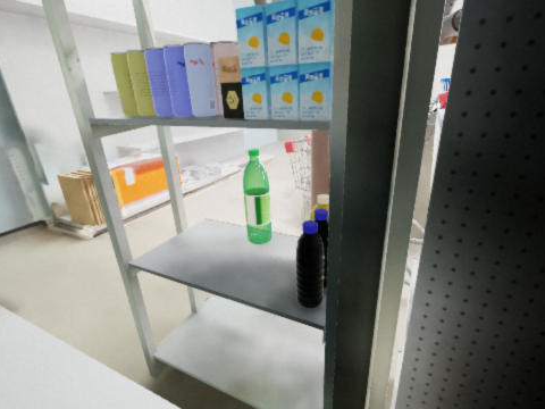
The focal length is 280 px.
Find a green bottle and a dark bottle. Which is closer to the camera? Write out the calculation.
Green bottle: at (258, 180), depth: about 83.0 cm
Dark bottle: at (307, 243), depth: about 57.7 cm
Compare the depths: 57.7 < 83.0
Answer: dark bottle
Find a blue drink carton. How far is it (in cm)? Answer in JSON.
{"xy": [277, 10], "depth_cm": 42.8}
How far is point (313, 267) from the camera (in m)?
0.588
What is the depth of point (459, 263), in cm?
42.0
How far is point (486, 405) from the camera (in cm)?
48.1
